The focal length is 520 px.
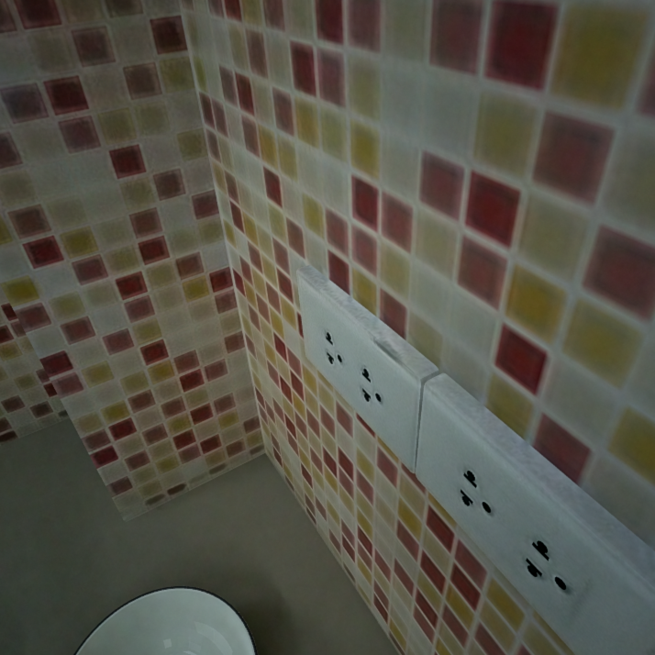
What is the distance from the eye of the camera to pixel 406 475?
0.315 m

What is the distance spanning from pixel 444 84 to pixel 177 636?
1.592 feet

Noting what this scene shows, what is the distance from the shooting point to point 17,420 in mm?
670

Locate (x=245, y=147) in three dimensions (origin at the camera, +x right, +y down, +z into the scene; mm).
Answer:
(-55, -119, 343)

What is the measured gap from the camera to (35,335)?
41.1 centimetres

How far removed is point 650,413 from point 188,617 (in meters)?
0.438

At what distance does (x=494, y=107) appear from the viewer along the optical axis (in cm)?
16.1

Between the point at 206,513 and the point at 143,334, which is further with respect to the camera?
the point at 206,513

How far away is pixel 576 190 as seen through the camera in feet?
0.483

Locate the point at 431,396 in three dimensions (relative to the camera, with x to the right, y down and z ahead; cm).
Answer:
(4.7, 3.1, 23.5)

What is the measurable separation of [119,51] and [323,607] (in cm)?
49.6

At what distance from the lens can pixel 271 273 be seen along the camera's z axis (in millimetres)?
389

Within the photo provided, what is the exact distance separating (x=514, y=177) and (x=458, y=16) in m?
0.052

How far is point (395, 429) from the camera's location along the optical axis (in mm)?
280

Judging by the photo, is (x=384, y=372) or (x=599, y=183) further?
(x=384, y=372)

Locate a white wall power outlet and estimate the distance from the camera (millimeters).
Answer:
(578,547), 184 millimeters

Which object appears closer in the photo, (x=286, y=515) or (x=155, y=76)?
(x=155, y=76)

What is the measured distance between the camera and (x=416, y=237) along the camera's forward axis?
22.1 centimetres
